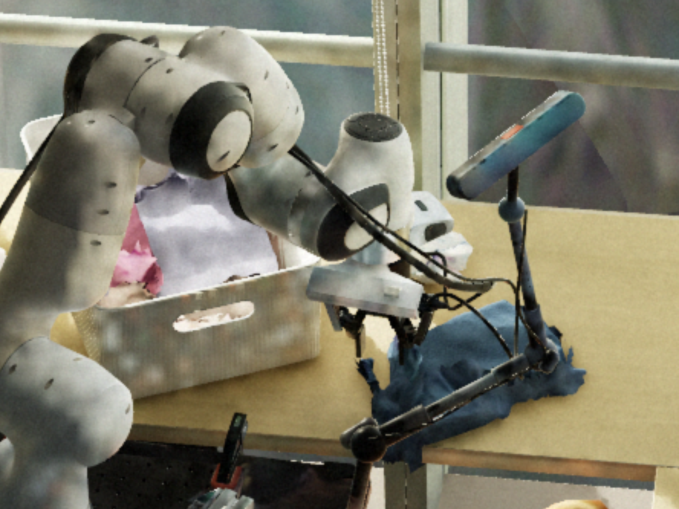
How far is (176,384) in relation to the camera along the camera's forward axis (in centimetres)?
446.1

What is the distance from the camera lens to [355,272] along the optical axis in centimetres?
426.3

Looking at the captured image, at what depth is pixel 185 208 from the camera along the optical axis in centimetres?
462.4

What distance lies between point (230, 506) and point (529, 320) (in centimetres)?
43.7

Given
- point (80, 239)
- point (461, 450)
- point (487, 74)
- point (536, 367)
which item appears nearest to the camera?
point (80, 239)

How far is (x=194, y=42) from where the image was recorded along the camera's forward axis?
3.91 meters

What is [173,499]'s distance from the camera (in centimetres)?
429.1

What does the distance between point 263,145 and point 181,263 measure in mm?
601

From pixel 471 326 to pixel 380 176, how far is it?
0.37 meters

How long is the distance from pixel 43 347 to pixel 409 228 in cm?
59.5

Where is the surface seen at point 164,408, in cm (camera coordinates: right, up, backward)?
(-21.2, -18.7, -444.5)

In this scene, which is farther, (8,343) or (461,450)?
(461,450)

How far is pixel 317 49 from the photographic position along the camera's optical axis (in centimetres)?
468.1

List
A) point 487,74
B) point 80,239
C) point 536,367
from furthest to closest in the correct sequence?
point 487,74 → point 536,367 → point 80,239

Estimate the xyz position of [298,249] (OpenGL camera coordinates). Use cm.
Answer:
(-5.0, 0.6, -451.4)

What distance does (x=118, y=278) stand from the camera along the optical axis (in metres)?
4.51

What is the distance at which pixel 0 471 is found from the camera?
3915 mm

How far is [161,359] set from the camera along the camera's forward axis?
4.43 meters

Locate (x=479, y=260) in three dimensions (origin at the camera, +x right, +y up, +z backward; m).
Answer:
(0.177, -0.008, -4.638)

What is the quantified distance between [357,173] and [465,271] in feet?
1.60

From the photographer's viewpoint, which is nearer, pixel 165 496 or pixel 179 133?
pixel 179 133

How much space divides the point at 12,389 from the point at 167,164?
0.28 m
